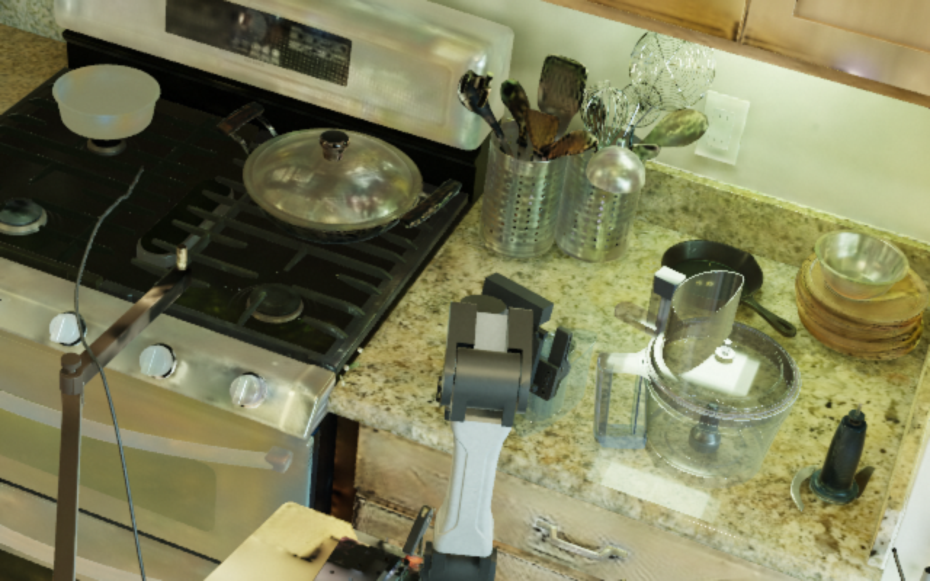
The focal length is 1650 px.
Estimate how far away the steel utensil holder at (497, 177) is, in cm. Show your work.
Physical span ≈ 11.9 cm
Edges: (483, 184), (560, 197)
Span in pixels = √((560 − 483)² + (197 − 184)²) = 78 px
Distance = focal length × physical span / span in pixels = 1650 × 11.9 / 78 = 251.7 cm
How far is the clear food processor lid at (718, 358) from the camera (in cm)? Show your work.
Physical span ≈ 22.9 cm
Edges: (661, 267), (754, 416)
Span in pixels = √((754 − 661)² + (416 − 267)²) = 176 px
Distance = focal length × physical span / span in pixels = 1650 × 22.9 / 176 = 214.7 cm
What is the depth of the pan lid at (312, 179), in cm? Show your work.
Physical span ≈ 27.1 cm
Edges: (243, 179), (421, 179)
Span in pixels = 421 − 243 = 178 px
Distance = focal length × physical span / span in pixels = 1650 × 27.1 / 178 = 251.2 cm
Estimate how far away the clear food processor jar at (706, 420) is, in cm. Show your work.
Physical span ≈ 24.1 cm
Edges: (594, 405), (778, 430)
Span in pixels = √((778 − 594)² + (430 − 405)²) = 186 px
Distance = focal length × physical span / span in pixels = 1650 × 24.1 / 186 = 213.8 cm
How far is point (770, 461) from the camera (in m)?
2.24
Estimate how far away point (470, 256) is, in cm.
255.4
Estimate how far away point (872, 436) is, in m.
2.31
